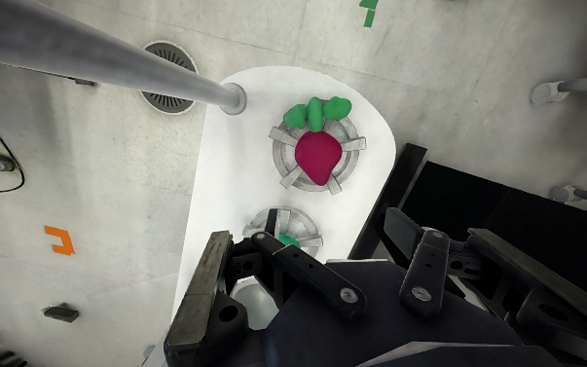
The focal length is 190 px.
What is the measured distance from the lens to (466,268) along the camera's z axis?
0.346ft

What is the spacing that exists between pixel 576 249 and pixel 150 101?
1.584 m

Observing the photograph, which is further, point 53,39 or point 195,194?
point 195,194

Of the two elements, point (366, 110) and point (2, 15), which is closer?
point (2, 15)

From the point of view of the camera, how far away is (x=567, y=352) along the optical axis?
6.2 centimetres

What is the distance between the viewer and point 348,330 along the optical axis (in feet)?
0.205

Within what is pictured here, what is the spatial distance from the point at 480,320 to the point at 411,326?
0.080ft

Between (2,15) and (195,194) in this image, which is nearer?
(2,15)

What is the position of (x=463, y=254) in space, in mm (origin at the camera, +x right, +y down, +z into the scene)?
(90, 37, 105)

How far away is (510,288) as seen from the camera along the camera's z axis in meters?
0.086

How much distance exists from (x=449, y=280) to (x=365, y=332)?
0.553 meters

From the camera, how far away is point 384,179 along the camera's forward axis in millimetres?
311

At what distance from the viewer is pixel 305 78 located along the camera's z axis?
27.2 cm

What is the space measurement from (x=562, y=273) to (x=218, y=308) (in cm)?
118.5

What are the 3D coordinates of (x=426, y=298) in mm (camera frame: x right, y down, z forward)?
(45, 39, 66)

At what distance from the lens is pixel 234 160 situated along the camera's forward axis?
314mm

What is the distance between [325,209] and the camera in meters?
0.333
